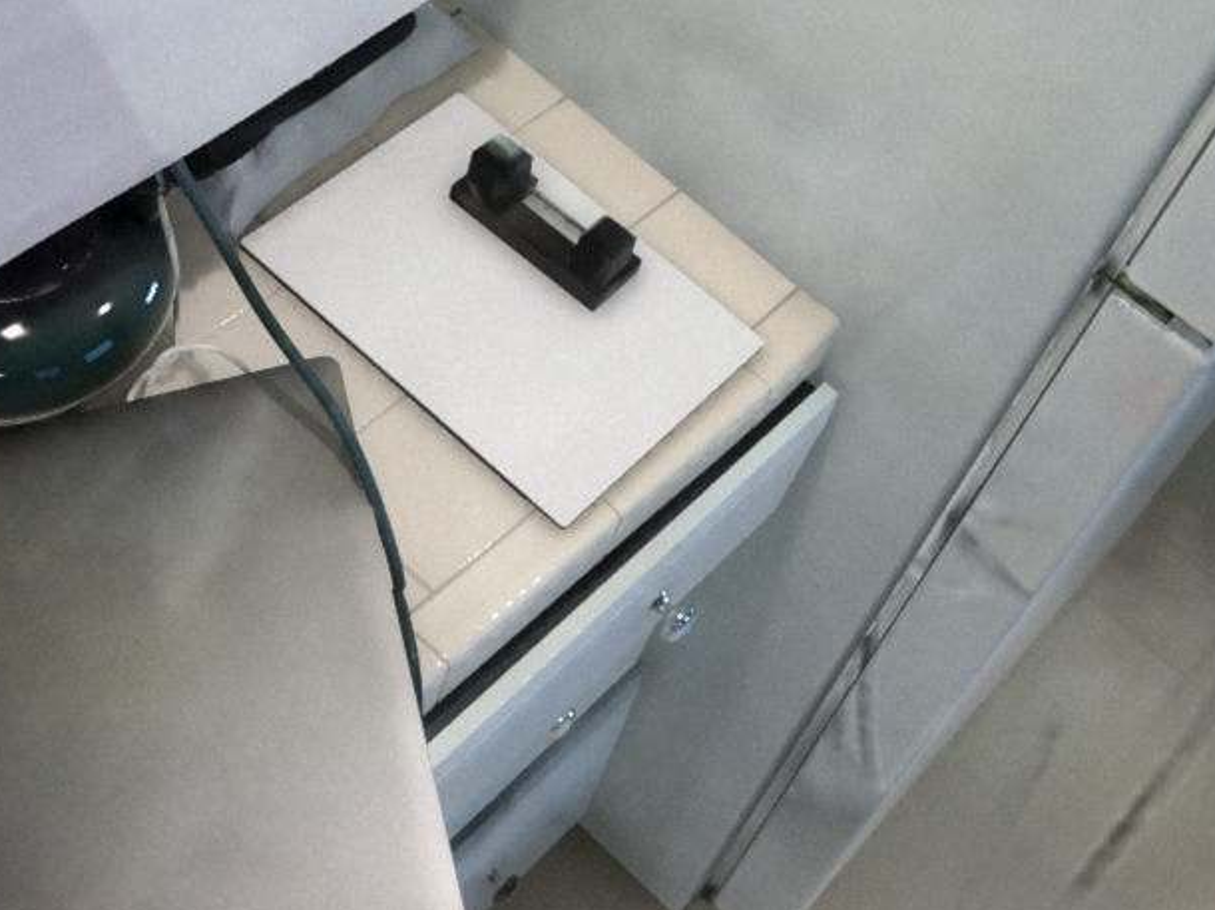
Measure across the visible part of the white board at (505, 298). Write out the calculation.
Physical size ~ 29.0 cm
Edges: (353, 163), (664, 438)
Apparent size = sqrt((664 - 353)**2 + (438 - 163)**2) = 415 px
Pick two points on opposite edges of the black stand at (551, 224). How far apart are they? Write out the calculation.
Physical size ~ 13.4 cm
Edges: (470, 160), (625, 283)
Apparent size = sqrt((625 - 470)**2 + (283 - 160)**2) = 198 px
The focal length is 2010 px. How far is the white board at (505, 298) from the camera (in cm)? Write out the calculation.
Depth = focal length * physical size / apparent size = 2010 * 29.0 / 415 = 140.5 cm
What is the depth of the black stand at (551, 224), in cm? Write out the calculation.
Depth = focal length * physical size / apparent size = 2010 * 13.4 / 198 = 136.0 cm
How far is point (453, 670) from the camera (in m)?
1.188
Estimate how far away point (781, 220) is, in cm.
140.6
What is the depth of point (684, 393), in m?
1.336
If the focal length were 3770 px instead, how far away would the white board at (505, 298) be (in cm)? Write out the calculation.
Depth = focal length * physical size / apparent size = 3770 * 29.0 / 415 = 263.4 cm
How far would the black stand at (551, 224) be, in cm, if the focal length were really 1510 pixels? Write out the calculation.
Depth = focal length * physical size / apparent size = 1510 * 13.4 / 198 = 102.2 cm
